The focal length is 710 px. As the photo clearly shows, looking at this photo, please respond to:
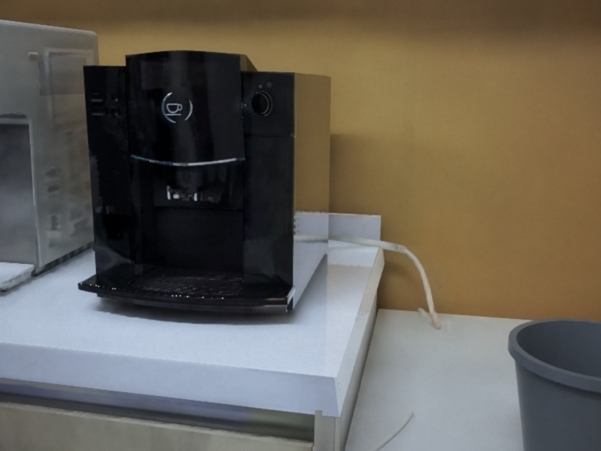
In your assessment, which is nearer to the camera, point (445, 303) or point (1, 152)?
point (1, 152)

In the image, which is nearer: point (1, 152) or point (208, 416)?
point (208, 416)

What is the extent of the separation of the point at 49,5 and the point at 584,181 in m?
1.07

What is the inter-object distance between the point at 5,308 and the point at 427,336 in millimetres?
688

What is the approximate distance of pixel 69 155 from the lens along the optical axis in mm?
1157

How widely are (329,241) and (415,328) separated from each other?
225 millimetres

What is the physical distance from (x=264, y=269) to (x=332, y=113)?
0.49 meters

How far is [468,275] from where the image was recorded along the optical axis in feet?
4.41

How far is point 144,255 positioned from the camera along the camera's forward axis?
38.63 inches

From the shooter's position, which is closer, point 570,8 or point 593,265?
point 570,8

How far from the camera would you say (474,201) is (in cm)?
131.4

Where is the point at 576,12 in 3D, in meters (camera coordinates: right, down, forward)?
(0.463, -0.359, 1.216)

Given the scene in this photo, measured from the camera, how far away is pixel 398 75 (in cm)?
129.0

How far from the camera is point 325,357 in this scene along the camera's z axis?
2.656 ft

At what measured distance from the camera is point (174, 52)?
2.810ft

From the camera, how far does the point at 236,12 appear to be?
1318mm

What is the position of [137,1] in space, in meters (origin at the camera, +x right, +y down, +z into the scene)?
(-0.316, -0.432, 1.348)
